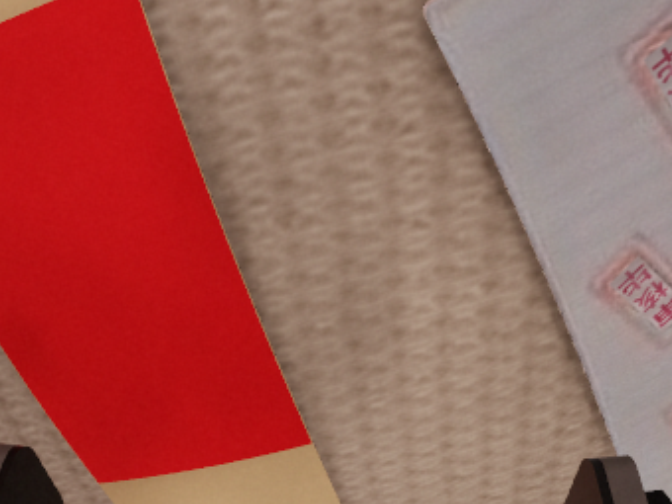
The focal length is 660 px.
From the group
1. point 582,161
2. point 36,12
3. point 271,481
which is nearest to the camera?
point 36,12

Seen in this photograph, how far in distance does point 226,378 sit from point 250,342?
13 millimetres

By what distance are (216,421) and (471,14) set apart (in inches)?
4.76

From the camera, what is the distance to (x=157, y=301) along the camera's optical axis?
0.151 m

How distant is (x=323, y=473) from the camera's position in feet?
0.618

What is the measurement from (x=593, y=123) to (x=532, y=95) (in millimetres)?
16

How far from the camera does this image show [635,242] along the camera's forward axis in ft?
0.482

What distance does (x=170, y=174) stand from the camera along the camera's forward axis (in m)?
0.135

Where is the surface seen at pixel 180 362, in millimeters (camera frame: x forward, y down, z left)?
(162, 28, 39)

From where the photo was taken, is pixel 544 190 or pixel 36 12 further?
pixel 544 190

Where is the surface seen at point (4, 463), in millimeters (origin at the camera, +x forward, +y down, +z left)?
(88, 32, 50)

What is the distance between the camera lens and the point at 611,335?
0.161 m

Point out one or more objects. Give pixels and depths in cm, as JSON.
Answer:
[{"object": "red bookmark", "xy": [115, 212], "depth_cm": 13.9}]

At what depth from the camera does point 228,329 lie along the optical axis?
157 mm

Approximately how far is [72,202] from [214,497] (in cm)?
10.3

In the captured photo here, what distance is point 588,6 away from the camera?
0.118m

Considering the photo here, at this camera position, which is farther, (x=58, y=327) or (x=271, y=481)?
(x=271, y=481)

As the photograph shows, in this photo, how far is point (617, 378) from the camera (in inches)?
6.69
